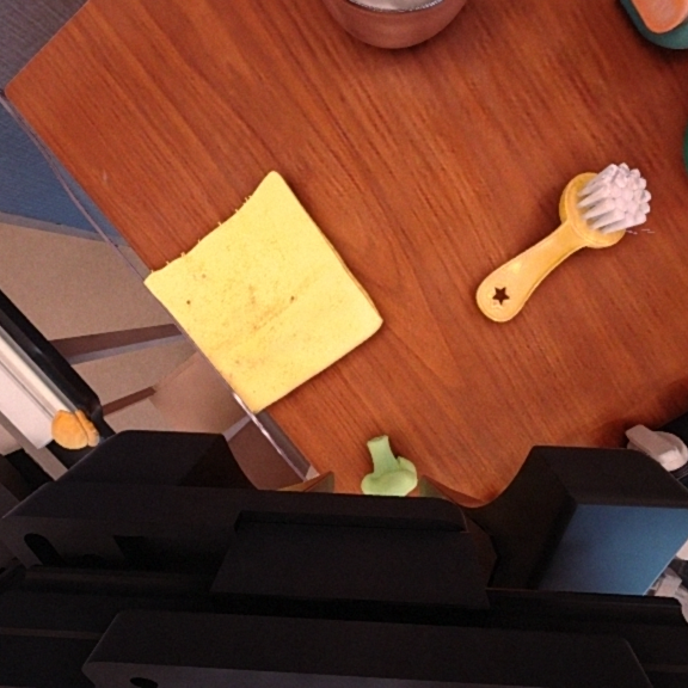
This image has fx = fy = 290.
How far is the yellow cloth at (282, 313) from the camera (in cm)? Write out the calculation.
Real size ≈ 10.2 cm
Opposite edges: (213, 230), (326, 367)
Apparent size = √((326 − 213)² + (367 − 230)²) = 178 px
Distance from the camera = focal length × real size / apparent size = 290 × 10.2 / 178 = 16.6 cm
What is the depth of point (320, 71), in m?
0.16
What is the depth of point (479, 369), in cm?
18.3
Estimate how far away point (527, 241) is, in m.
0.17
